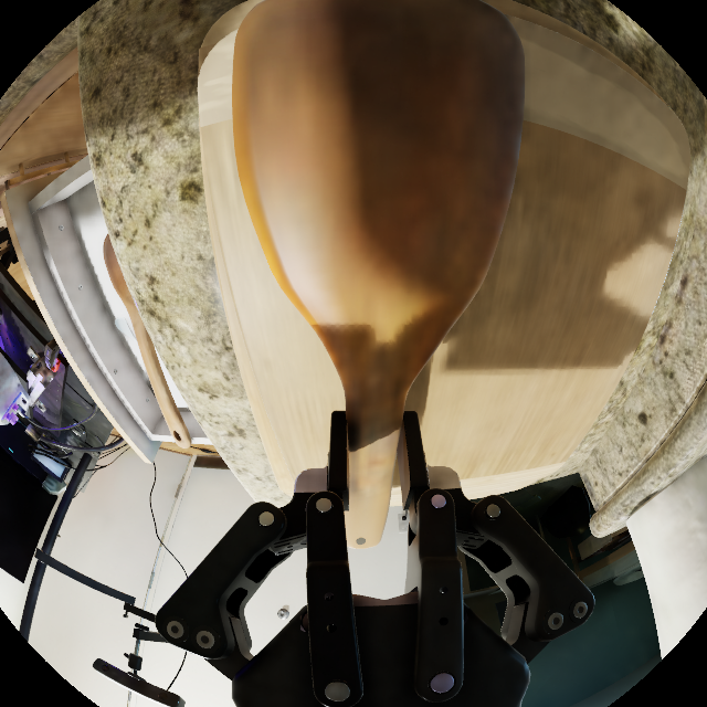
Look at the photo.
which is nearer, the wooden utensil at pixel (368, 92) or point (647, 261) the wooden utensil at pixel (368, 92)
Camera distance of point (183, 517) (centimeters)? No need to be exact. Don't use digits. one hundred forty-four centimetres
Tell me the distance from the viewpoint to point (320, 281). In centimeters, please. No need to be exact. Don't use digits. eight centimetres
Estimate the distance from the camera to point (601, 407). In centimeters, please. No need to be exact. Don't use digits. twenty centimetres
